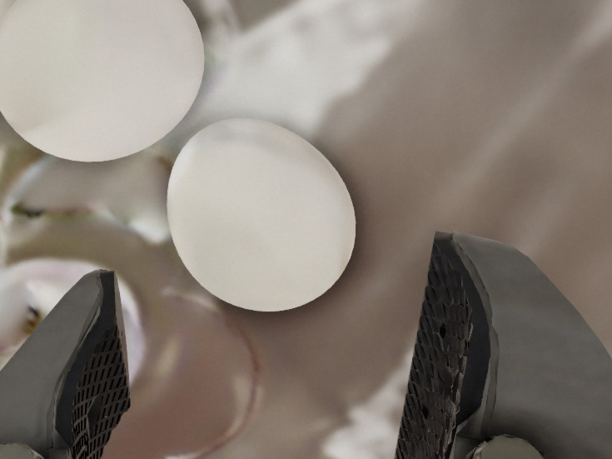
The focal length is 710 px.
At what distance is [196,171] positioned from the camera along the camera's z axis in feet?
0.474

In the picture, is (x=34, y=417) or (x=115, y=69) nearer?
(x=34, y=417)

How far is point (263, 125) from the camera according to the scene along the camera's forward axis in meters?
0.143

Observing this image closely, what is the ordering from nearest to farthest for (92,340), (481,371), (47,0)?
(481,371), (92,340), (47,0)

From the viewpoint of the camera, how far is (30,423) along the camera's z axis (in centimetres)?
9.4

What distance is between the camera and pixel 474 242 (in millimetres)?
98

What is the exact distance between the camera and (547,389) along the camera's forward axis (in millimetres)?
83

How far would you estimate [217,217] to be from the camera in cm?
14.7

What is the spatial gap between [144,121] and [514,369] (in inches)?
3.45

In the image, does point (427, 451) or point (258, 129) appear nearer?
point (427, 451)

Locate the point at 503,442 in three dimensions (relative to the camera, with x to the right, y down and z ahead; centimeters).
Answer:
(2.1, 2.3, 7.8)

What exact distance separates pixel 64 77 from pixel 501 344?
9.7cm

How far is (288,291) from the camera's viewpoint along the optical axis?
15.2 cm

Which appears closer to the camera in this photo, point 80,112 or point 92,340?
point 92,340

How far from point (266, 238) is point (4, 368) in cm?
6.2

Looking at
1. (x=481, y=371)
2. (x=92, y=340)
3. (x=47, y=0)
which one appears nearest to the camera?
(x=481, y=371)

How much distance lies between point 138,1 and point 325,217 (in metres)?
0.055

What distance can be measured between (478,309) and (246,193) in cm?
6.8

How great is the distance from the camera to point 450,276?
0.095 meters

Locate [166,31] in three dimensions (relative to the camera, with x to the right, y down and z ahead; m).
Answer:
(-0.026, -0.037, 0.134)

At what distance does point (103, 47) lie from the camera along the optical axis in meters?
0.134

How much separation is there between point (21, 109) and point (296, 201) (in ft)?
0.190

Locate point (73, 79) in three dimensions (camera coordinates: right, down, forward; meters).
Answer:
(-0.045, -0.029, 0.136)
